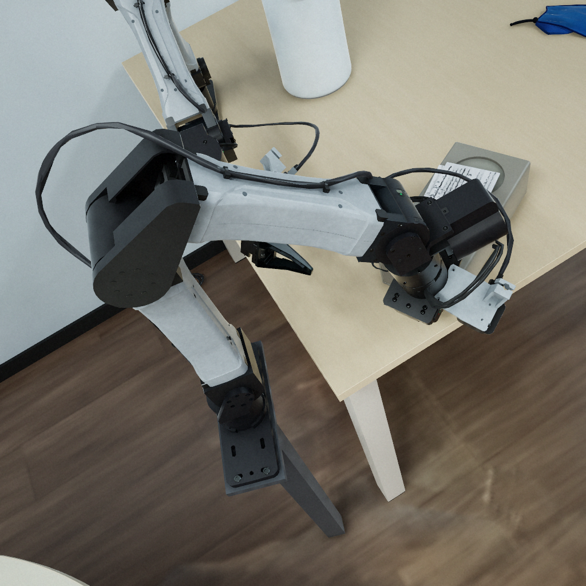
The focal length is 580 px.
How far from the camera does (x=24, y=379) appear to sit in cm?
188.0

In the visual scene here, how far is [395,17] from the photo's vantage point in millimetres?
1233

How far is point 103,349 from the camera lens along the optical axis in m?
1.875

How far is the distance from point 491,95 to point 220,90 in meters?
0.548

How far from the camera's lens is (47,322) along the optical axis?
1.834m

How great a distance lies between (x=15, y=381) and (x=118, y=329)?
1.205 ft

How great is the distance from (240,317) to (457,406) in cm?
70.5

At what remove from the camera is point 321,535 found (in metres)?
1.418

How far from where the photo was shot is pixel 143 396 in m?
1.746

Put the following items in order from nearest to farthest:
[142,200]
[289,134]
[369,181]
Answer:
[142,200], [369,181], [289,134]

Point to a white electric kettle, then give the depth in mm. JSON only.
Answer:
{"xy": [297, 32], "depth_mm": 1031}

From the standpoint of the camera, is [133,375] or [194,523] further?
[133,375]

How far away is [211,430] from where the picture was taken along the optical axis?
5.368ft

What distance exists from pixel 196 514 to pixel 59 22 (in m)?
1.219

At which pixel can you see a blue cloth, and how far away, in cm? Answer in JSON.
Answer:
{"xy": [551, 24], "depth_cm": 109.4}

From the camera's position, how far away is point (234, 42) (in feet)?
4.332

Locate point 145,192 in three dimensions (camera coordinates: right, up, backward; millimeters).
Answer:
(-129, 88, -508)

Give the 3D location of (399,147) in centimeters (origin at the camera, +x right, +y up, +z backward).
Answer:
(18.7, 25.5, -102.3)
